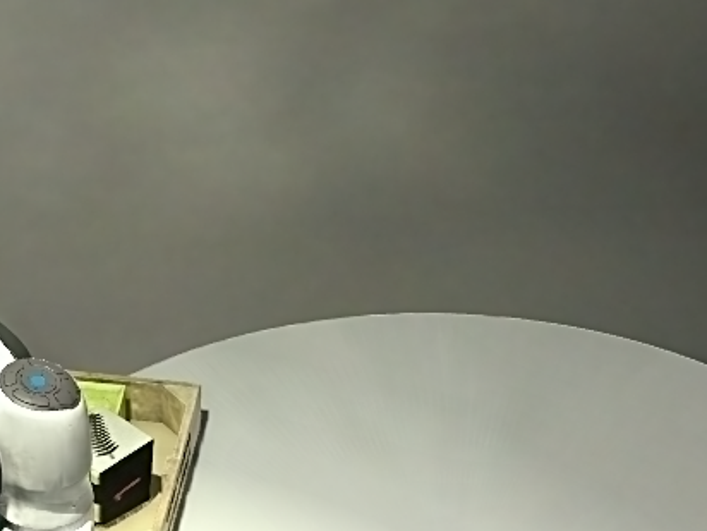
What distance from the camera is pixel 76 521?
404.9cm

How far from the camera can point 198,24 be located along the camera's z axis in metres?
4.90

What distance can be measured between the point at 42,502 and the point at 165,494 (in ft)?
1.82

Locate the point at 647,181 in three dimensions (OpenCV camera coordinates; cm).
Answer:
(32.2, -9.2, 507.8)

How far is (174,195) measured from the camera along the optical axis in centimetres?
501.6

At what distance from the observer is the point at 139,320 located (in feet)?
16.75

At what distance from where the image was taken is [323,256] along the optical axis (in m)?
5.08

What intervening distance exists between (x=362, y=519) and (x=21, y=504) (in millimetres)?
673

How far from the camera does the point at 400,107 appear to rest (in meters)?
4.99

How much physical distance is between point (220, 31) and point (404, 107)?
0.23 metres

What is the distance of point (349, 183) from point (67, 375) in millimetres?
1062

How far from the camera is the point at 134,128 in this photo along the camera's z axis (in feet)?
16.27

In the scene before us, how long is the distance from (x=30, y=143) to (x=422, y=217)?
0.44 metres

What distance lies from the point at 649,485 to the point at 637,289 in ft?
1.66

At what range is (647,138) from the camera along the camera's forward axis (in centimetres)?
504.5

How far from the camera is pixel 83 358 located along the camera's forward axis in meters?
5.13

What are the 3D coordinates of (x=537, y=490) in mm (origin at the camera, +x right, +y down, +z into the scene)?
(186, 227, 4683)

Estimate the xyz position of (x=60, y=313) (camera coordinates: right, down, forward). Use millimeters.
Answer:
(-321, 53, 5088)
